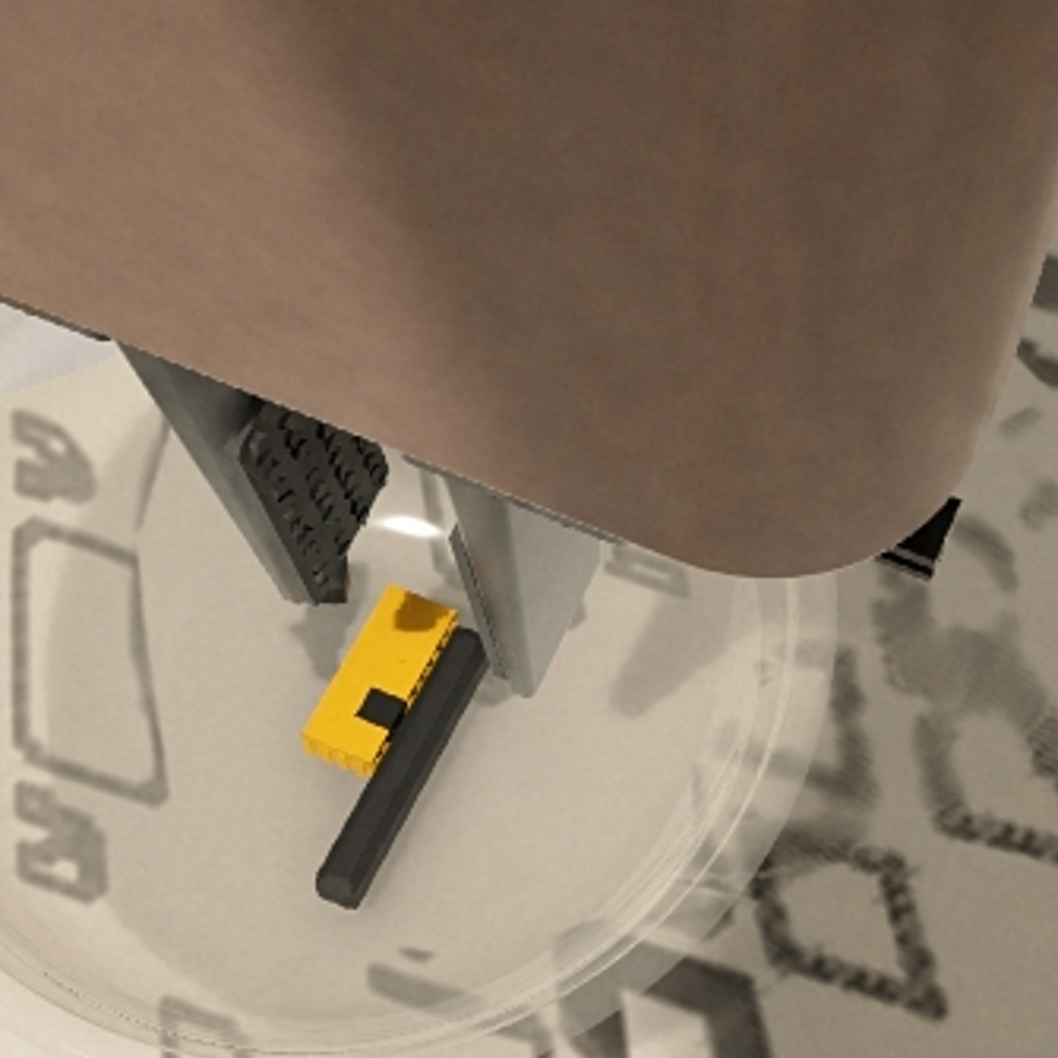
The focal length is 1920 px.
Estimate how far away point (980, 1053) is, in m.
0.312
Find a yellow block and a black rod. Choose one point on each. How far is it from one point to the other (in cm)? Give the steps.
Yellow block: at (367, 674), depth ≈ 32.5 cm
Black rod: at (418, 759), depth ≈ 31.9 cm
Gap in the image plane ≈ 1.7 cm
Depth gap = 32.5 - 31.9 = 0.6 cm
Distance = √(gap in the image plane² + depth gap²) = √(1.7² + 0.6²) = 1.8 cm
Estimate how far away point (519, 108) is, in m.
0.120
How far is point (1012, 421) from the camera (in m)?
0.366
